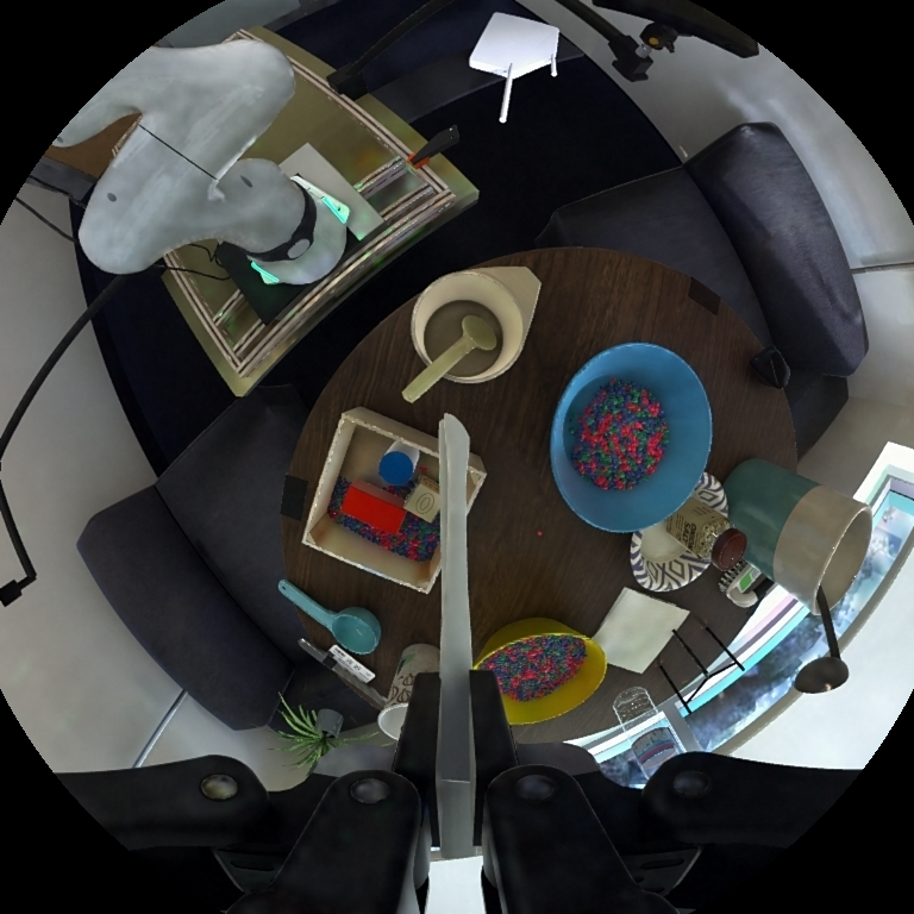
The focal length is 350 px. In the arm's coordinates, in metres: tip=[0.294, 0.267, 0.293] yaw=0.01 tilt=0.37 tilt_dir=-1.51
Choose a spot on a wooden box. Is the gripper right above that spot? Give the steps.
Wooden box: at (355, 433)
Spot straight below the gripper: (450, 450)
Gap right in the picture: about -0.094 m
Gap up in the picture: about 0.018 m
Picture right, in the arm's axes = (cos(yaw), sin(yaw)) = (cos(0.01), sin(0.01)) = (1.000, 0.010)
Picture up, in the arm's axes = (-sin(yaw), cos(yaw)) = (-0.010, 1.000)
Move = gap right * picture right + gap up * picture up = -0.094 * (1.000, 0.010) + 0.018 * (-0.010, 1.000) = (-0.094, 0.017) m
Target = tip + move = (0.294, 0.267) + (-0.094, 0.017) = (0.200, 0.284) m
Length of the move = sqrt((-0.094)^2 + 0.017^2) = 0.096 m
Lined up (within 0.02 m)? 0.096 >= 0.02, so no
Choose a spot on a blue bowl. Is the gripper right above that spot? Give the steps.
Blue bowl: at (652, 498)
Spot straight below the gripper: (450, 450)
Gap right in the picture: about 0.208 m
Gap up in the picture: about -0.043 m
Picture right, in the arm's axes = (cos(yaw), sin(yaw)) = (cos(0.01), sin(0.01)) = (1.000, 0.010)
Picture up, in the arm's axes = (-sin(yaw), cos(yaw)) = (-0.010, 1.000)
Move = gap right * picture right + gap up * picture up = 0.208 * (1.000, 0.010) + (-0.043) * (-0.010, 1.000) = (0.208, -0.041) m
Target = tip + move = (0.294, 0.267) + (0.208, -0.041) = (0.502, 0.226) m
Length of the move = sqrt(0.208^2 + (-0.041)^2) = 0.212 m
Lined up (within 0.02 m)? 0.212 >= 0.02, so no
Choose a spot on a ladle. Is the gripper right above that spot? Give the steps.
Ladle: at (824, 605)
Spot straight below the gripper: (450, 450)
Gap right in the picture: about 0.380 m
Gap up in the picture: about -0.121 m
Picture right, in the arm's axes = (cos(yaw), sin(yaw)) = (cos(0.01), sin(0.01)) = (1.000, 0.010)
Picture up, in the arm's axes = (-sin(yaw), cos(yaw)) = (-0.010, 1.000)
Move = gap right * picture right + gap up * picture up = 0.380 * (1.000, 0.010) + (-0.121) * (-0.010, 1.000) = (0.381, -0.117) m
Target = tip + move = (0.294, 0.267) + (0.381, -0.117) = (0.675, 0.150) m
Length of the move = sqrt(0.381^2 + (-0.117)^2) = 0.399 m
Lined up (within 0.02 m)? 0.399 >= 0.02, so no
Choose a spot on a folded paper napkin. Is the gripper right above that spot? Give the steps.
Folded paper napkin: at (631, 624)
Spot straight below the gripper: (450, 450)
Gap right in the picture: about 0.245 m
Gap up in the picture: about -0.243 m
Picture right, in the arm's axes = (cos(yaw), sin(yaw)) = (cos(0.01), sin(0.01)) = (1.000, 0.010)
Picture up, in the arm's axes = (-sin(yaw), cos(yaw)) = (-0.010, 1.000)
Move = gap right * picture right + gap up * picture up = 0.245 * (1.000, 0.010) + (-0.243) * (-0.010, 1.000) = (0.247, -0.241) m
Target = tip + move = (0.294, 0.267) + (0.247, -0.241) = (0.541, 0.026) m
Length of the move = sqrt(0.247^2 + (-0.241)^2) = 0.345 m
Lined up (within 0.02 m)? 0.345 >= 0.02, so no
